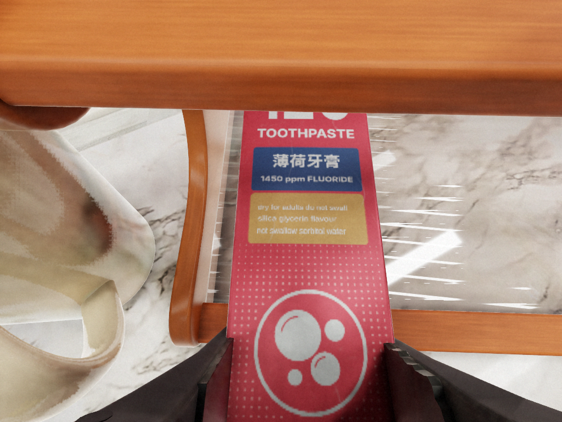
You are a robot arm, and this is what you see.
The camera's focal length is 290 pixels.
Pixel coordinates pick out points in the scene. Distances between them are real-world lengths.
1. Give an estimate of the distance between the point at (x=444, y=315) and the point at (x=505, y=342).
0.031 metres
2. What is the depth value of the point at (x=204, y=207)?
0.158 metres
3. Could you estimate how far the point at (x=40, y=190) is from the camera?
0.092 metres
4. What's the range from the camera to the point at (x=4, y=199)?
0.080 metres
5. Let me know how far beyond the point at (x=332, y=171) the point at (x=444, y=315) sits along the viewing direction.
0.038 metres
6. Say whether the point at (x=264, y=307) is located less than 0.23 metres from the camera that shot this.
yes
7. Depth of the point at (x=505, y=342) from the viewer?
0.149 metres
